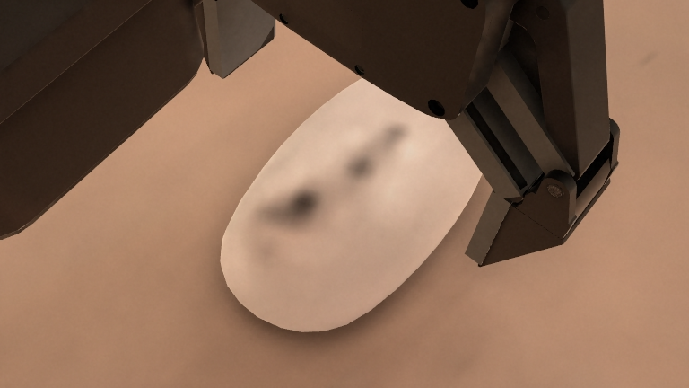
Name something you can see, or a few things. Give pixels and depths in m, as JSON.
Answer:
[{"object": "white computer mouse", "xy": [294, 261], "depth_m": 0.242}]

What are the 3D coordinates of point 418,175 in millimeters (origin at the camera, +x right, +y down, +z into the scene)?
(24, -6, 254)

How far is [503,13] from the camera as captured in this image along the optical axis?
0.16 metres

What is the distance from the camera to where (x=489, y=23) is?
0.514ft

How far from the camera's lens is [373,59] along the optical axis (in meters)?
0.18

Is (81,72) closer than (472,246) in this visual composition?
Yes

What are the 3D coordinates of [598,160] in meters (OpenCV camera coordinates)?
(0.067, -0.009, 0.209)

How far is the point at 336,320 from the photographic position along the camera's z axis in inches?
9.84

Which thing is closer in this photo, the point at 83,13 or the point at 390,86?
the point at 83,13

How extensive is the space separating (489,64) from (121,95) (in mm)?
96

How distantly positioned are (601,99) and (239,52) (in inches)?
5.03

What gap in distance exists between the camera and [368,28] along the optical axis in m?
0.18

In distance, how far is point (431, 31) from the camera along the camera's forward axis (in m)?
0.17

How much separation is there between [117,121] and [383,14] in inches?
3.27

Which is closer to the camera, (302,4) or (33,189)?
(33,189)

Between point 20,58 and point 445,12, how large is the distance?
0.318 ft

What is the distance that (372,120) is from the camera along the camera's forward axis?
26.8 centimetres

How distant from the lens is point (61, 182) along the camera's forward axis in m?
0.10
